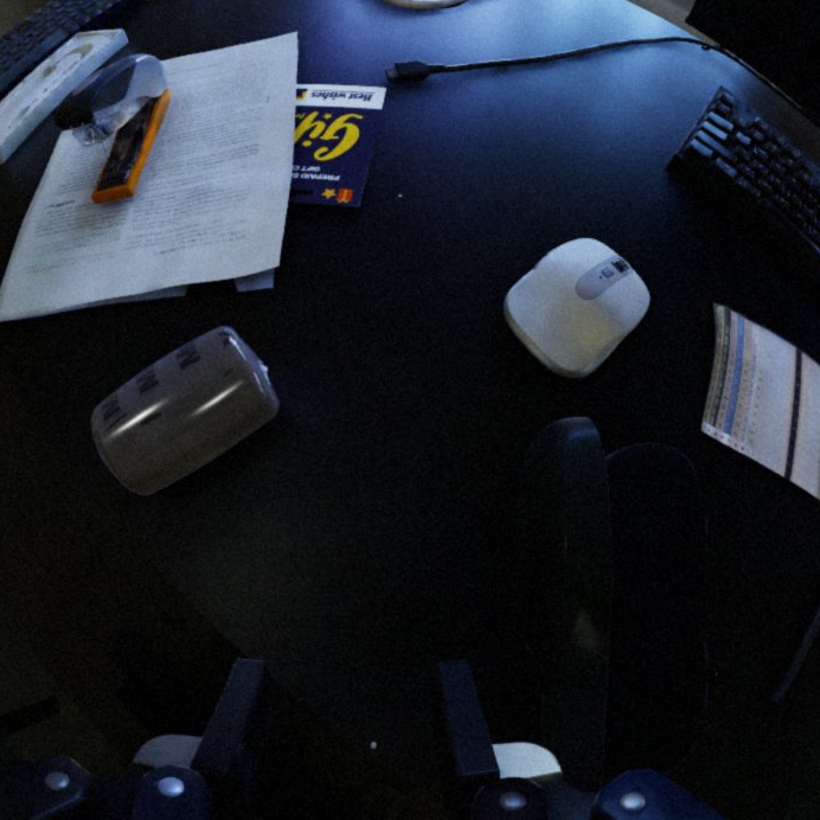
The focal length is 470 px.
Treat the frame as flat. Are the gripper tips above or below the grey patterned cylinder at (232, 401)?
below
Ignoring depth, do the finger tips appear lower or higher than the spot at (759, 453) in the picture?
lower
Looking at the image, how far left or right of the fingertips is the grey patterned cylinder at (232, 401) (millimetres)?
left by 53
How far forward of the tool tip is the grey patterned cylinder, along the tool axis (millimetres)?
94
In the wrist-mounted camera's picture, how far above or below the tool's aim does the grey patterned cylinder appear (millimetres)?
up by 61
